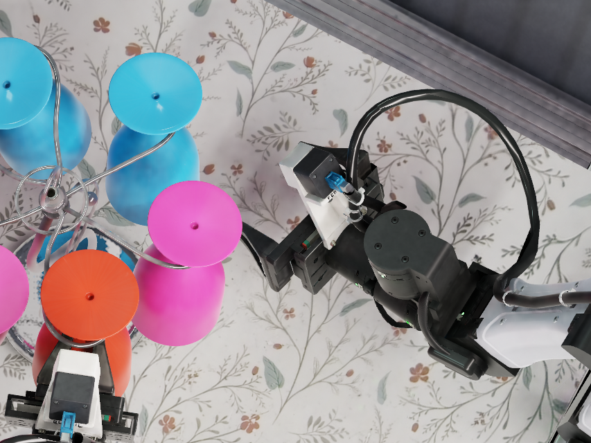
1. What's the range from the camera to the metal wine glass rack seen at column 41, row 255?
About 207 cm
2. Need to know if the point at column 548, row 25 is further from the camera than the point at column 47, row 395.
Yes
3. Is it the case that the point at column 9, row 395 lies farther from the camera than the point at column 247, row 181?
No
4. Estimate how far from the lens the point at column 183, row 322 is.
About 187 cm
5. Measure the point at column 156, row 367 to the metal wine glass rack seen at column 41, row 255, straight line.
About 15 cm
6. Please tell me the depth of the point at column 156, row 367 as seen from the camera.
About 207 cm
